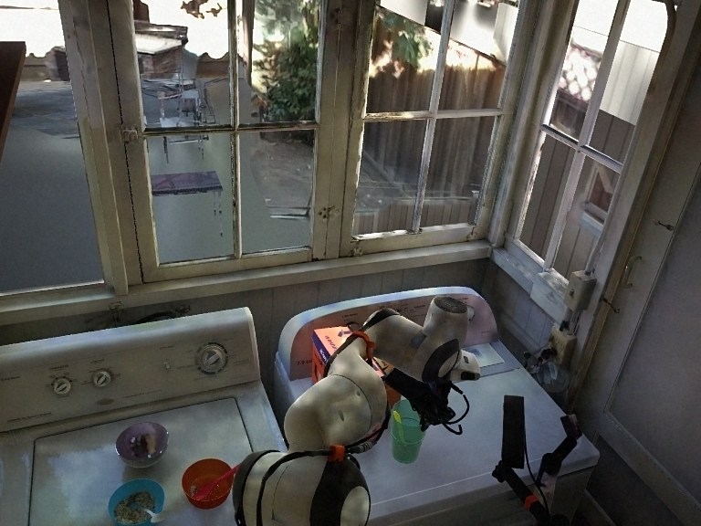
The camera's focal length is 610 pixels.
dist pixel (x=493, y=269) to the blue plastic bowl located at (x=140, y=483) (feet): 4.6
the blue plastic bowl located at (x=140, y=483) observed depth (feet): 4.5
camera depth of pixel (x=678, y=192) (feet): 4.9
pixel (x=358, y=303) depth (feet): 6.1
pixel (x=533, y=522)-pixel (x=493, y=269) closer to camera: pixel (x=533, y=522)
